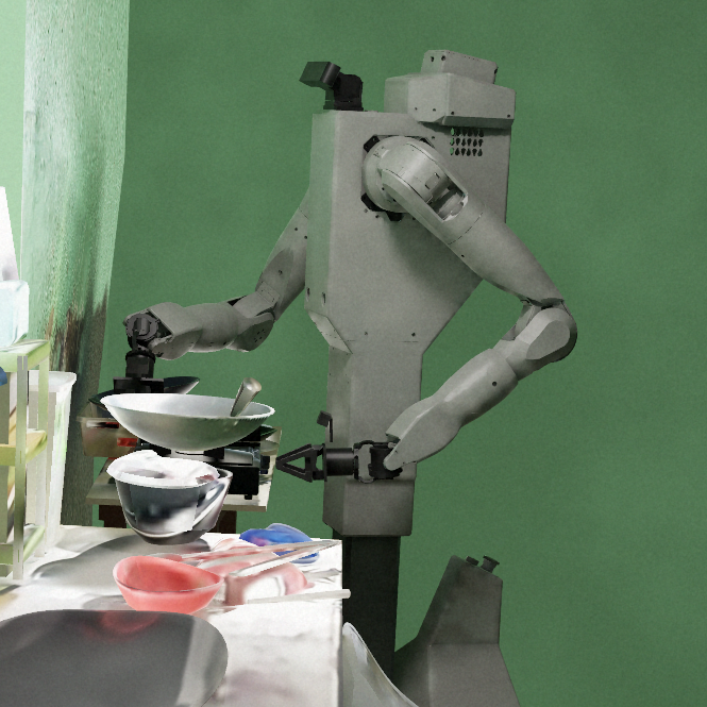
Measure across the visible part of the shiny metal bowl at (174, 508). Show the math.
Physical size ≈ 16.8 cm
Opposite edges: (124, 514), (223, 503)
Apparent size = √((223 - 124)² + (514 - 503)²) = 100 px
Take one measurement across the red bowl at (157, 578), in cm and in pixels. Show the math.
Physical size ≈ 14.9 cm
Opposite edges: (116, 580), (218, 589)
Apparent size = √((218 - 116)² + (589 - 580)²) = 102 px
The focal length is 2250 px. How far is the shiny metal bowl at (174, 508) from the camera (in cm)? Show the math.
Distance from the camera = focal length × physical size / apparent size = 2250 × 16.8 / 100 = 378.0 cm
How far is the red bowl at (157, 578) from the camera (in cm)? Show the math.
Distance from the camera = focal length × physical size / apparent size = 2250 × 14.9 / 102 = 328.7 cm
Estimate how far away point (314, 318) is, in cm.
479.4
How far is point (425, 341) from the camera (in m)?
4.727
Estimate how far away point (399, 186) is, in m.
4.474
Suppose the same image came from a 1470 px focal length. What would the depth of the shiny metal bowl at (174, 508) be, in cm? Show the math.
Distance from the camera = focal length × physical size / apparent size = 1470 × 16.8 / 100 = 247.0 cm
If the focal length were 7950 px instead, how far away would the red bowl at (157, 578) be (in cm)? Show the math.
Distance from the camera = focal length × physical size / apparent size = 7950 × 14.9 / 102 = 1161.3 cm
